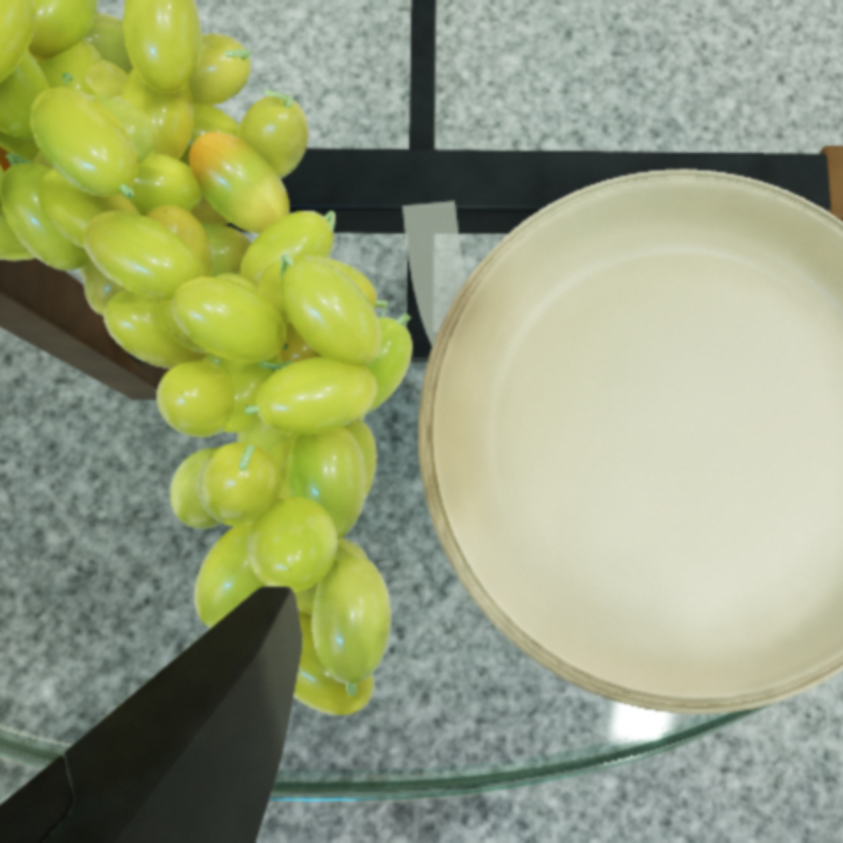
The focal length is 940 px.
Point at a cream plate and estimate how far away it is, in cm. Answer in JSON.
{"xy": [684, 473], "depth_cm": 35.7}
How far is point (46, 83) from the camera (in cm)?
25.8
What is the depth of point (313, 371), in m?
0.248
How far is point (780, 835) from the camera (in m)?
0.703
